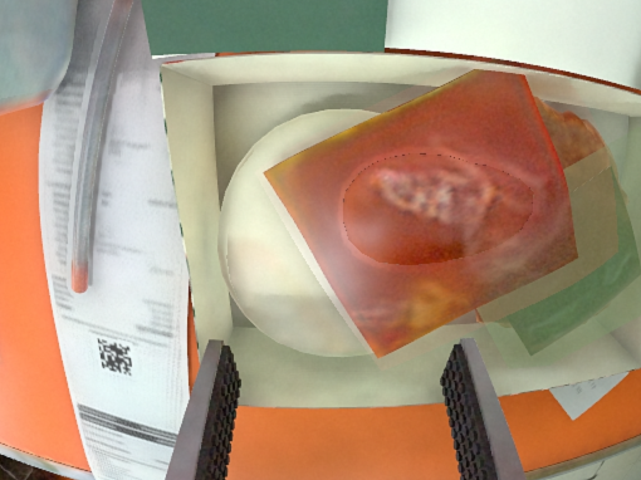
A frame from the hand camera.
Along the approach direction, how far must the gripper still advance to reach the pen at (118,14)?
=> 6.0cm
Is the gripper to the left of the pen at (118,14) in the image?
=> no
